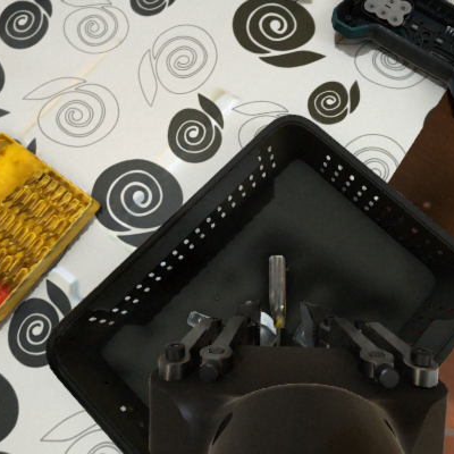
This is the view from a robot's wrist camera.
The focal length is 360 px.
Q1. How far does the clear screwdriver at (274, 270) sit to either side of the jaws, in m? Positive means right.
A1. -0.003

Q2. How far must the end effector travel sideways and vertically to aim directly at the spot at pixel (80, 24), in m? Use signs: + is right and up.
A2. (-0.188, 0.233)

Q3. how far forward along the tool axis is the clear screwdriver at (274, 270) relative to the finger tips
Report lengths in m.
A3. 0.052

